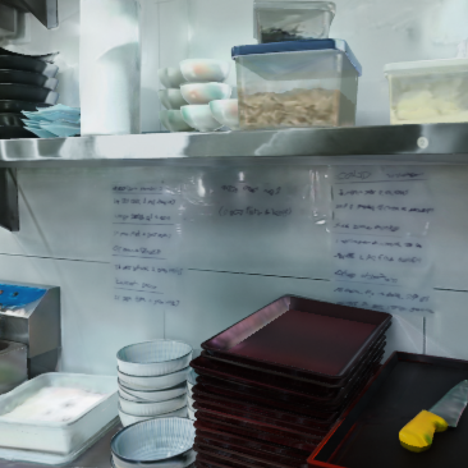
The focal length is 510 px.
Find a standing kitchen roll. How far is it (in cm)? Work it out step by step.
Pixel: (115, 63)
Endpoints: (79, 63), (141, 63)
Size in pixels = 141 - 79 = 62 px
True size ≈ 10.1 cm
Distance = focal length * true size / size in pixels = 510 * 10.1 / 62 = 83.1 cm
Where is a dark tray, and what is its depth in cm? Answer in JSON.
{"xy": [335, 347], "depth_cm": 84.6}
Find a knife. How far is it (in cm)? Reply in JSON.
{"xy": [434, 420], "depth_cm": 69.2}
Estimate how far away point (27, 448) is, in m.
1.030
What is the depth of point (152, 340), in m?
1.162
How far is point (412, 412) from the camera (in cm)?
74.9
